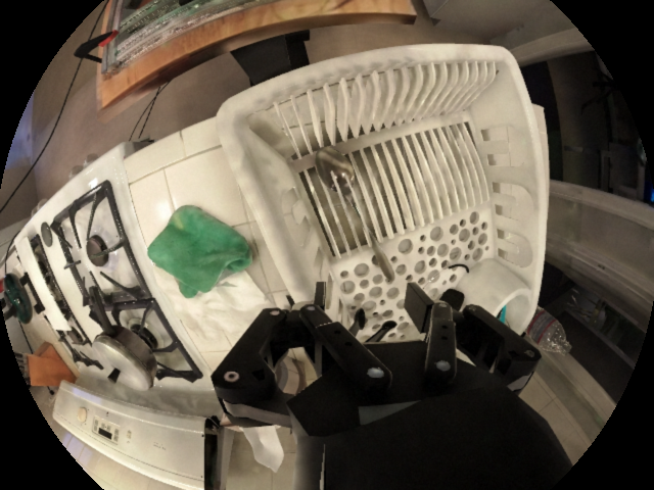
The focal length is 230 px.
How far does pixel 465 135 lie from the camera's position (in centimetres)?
26.0

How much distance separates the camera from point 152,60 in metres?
0.22

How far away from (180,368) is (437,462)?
596 millimetres

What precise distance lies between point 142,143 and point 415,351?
0.47 metres

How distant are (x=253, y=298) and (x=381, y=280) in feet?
0.64

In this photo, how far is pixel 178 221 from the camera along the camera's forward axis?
0.28m

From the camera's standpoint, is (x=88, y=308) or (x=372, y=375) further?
(x=88, y=308)

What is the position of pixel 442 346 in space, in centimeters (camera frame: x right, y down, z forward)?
(4.6, 4.0, 7.7)

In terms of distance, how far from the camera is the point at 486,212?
30.3cm

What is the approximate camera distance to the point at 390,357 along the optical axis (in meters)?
0.08

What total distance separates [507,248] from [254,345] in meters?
0.39

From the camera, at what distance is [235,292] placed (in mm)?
326

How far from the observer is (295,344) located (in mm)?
112

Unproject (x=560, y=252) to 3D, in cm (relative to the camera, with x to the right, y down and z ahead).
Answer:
(137.6, 4.5, 84.1)

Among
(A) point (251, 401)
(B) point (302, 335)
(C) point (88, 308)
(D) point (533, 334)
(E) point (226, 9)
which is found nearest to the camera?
(A) point (251, 401)

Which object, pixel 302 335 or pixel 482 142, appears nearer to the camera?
pixel 302 335

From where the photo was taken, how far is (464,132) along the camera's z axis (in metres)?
0.26
